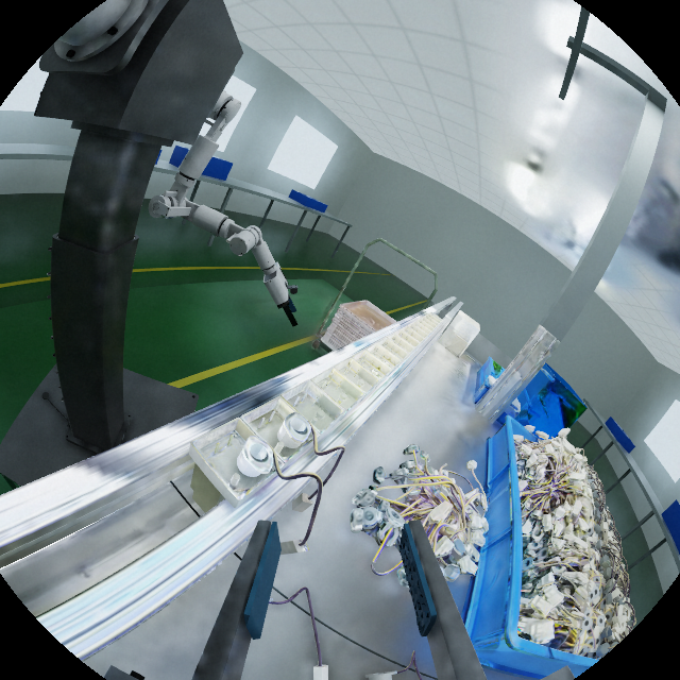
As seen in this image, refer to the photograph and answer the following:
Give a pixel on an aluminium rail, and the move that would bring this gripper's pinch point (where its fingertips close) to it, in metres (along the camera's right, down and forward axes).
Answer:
(173,573), offset (-0.093, 0.039, -0.007)

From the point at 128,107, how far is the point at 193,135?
10.72 inches

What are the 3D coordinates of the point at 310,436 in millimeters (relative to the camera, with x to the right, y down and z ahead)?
(-26, 86, 243)

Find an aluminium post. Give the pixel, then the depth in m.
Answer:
[500, 391], 0.757 m

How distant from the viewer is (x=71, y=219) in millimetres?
286

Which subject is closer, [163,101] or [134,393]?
[163,101]

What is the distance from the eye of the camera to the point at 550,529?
1.083 ft

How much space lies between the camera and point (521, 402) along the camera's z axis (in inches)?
37.63

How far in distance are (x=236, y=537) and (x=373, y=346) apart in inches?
14.32

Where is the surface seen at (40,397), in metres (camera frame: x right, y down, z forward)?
(-0.934, 0.181, 0.519)

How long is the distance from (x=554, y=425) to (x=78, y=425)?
1536 millimetres

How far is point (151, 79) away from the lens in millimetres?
179

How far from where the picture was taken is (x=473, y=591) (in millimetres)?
257

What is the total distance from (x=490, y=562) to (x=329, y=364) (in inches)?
15.36

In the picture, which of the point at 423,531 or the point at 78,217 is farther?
the point at 78,217

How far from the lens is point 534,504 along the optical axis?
381 millimetres

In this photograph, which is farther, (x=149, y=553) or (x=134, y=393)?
(x=134, y=393)

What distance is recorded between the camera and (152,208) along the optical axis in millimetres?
617

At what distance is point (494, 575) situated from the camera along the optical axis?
0.256 meters
